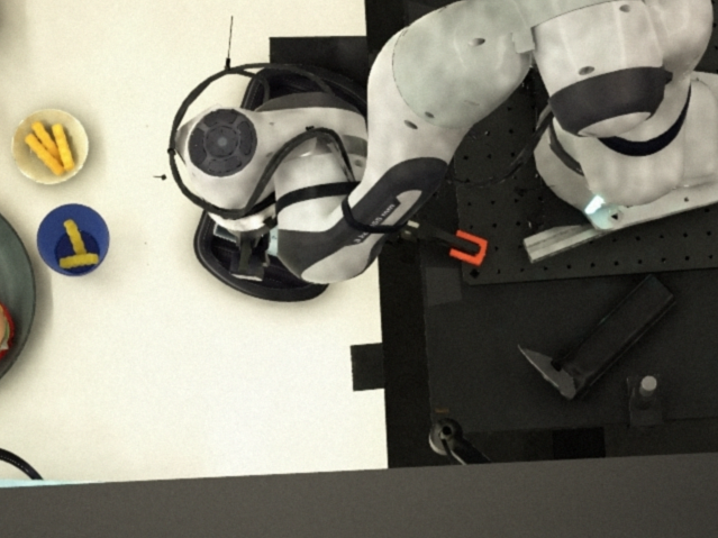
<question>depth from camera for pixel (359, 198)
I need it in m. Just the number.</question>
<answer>3.88</answer>
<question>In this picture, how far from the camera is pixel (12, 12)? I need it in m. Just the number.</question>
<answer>4.47</answer>
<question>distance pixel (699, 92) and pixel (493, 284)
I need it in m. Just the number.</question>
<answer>0.31</answer>
